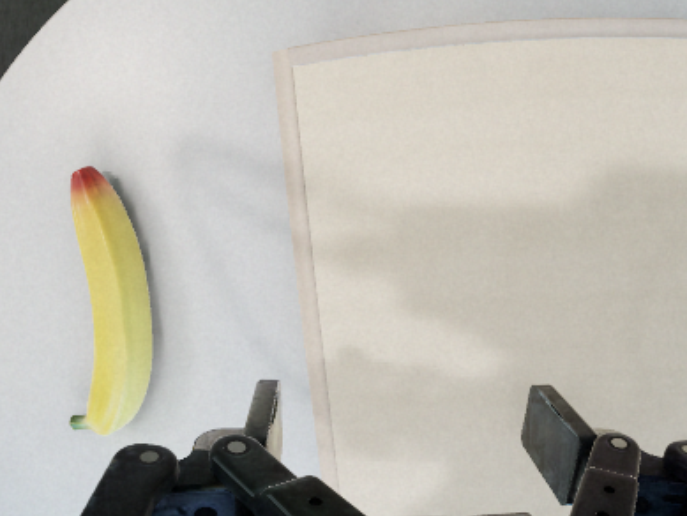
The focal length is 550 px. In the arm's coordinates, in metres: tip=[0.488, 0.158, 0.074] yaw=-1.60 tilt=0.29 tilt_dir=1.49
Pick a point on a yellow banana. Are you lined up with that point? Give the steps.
Yellow banana: at (112, 267)
Spot straight below the gripper: (423, 338)
Offset right in the picture ≈ -0.173 m
Offset up in the picture ≈ 0.013 m
Picture right, in the arm's axes = (cos(yaw), sin(yaw)) = (cos(-1.60), sin(-1.60)) = (-0.029, -1.000)
Picture up, in the arm's axes = (-sin(yaw), cos(yaw)) = (1.000, -0.029)
Move = offset right × picture right + offset up × picture up = -0.173 × (-0.029, -1.000) + 0.013 × (1.000, -0.029) = (0.018, 0.173) m
Goal = tip + move = (0.488, 0.158) + (0.018, 0.173) = (0.506, 0.331) m
Length of the move = √(0.018² + 0.173²) = 0.174 m
Lined up (within 0.02 m)? 0.174 ≥ 0.02, so no
